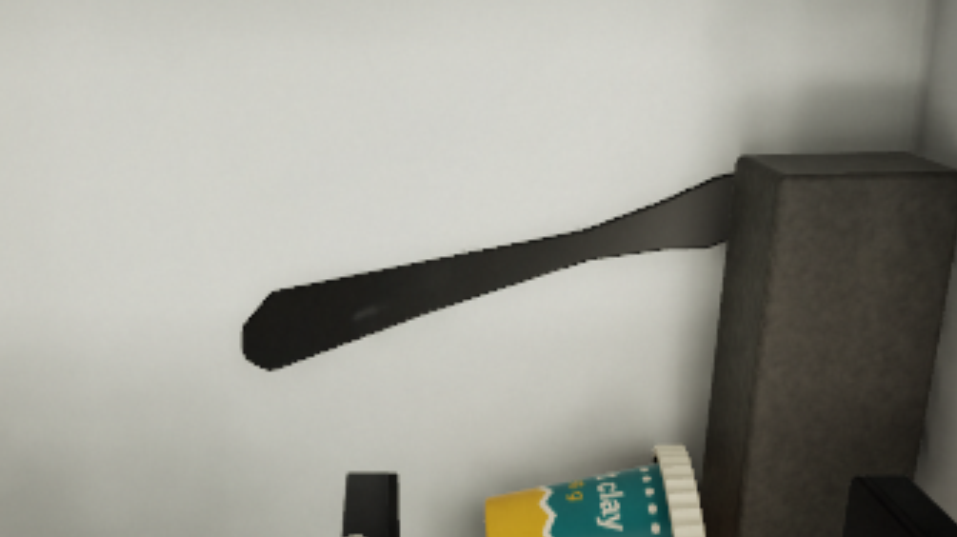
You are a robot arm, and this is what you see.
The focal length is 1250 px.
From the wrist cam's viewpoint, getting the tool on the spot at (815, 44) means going up.
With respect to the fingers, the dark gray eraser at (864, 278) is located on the right.
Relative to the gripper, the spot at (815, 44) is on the right.
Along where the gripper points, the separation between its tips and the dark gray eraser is 15.7 cm.
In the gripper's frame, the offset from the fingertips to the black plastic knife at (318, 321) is 4.8 cm left, 2.3 cm down and 17.7 cm forward.
